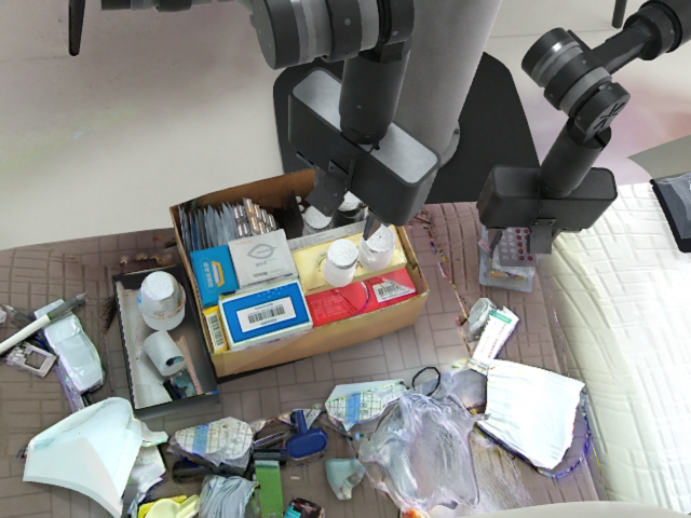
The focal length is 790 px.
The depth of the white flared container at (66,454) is 887 millimeters.
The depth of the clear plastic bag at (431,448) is 906 millimeters.
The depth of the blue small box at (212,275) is 931 millimeters.
